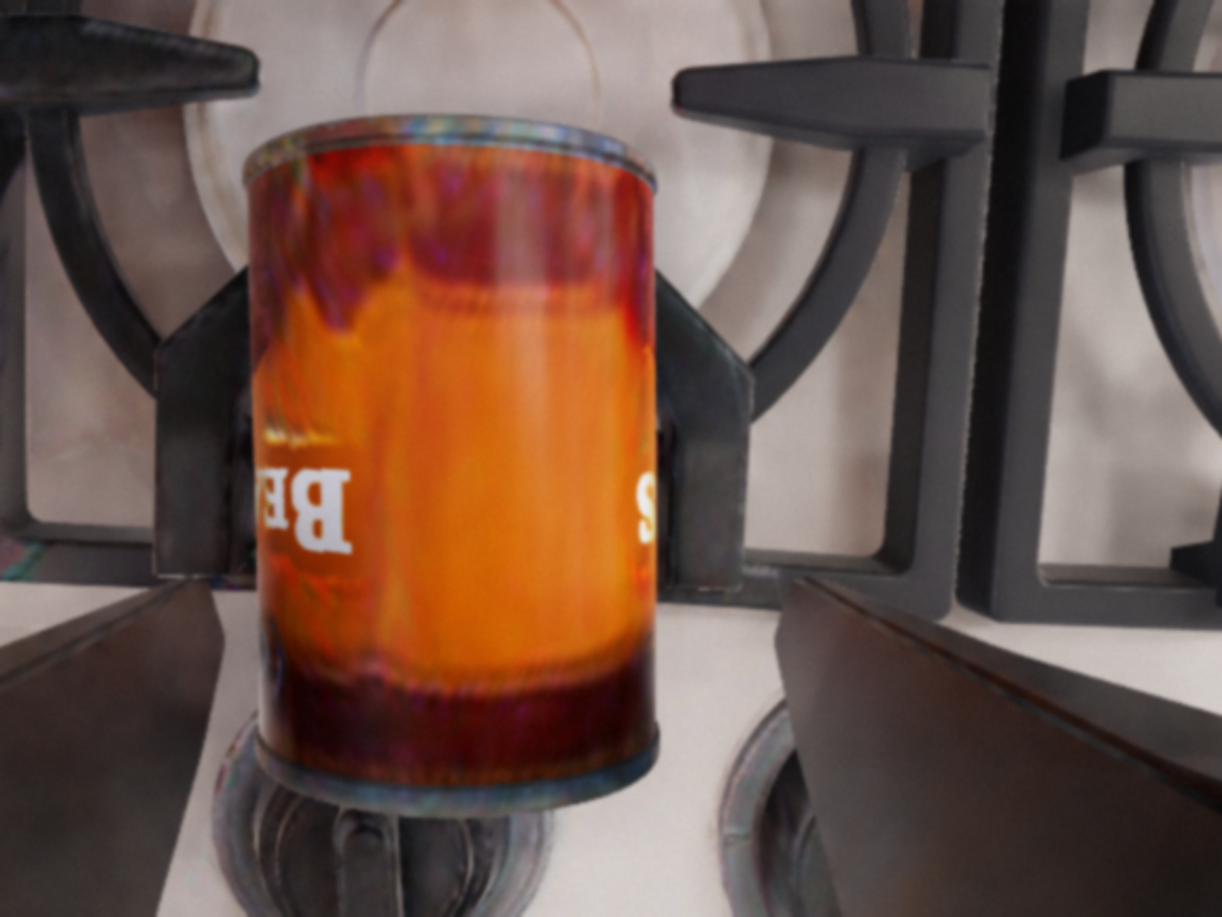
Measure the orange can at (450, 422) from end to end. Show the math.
Actual span ≈ 6.4 cm
Opposite edges: (449, 115), (452, 817)
Span in pixels = √((452 − 449)² + (817 − 115)²) = 702 px
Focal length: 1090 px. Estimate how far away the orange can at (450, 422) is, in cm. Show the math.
Depth = focal length × actual span ÷ span in pixels = 1090 × 6.4 ÷ 702 = 9.9 cm
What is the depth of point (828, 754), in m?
0.105
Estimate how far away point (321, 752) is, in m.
0.105
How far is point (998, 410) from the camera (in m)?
0.151
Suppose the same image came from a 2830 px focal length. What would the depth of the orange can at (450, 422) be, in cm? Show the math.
Depth = focal length × actual span ÷ span in pixels = 2830 × 6.4 ÷ 702 = 25.8 cm
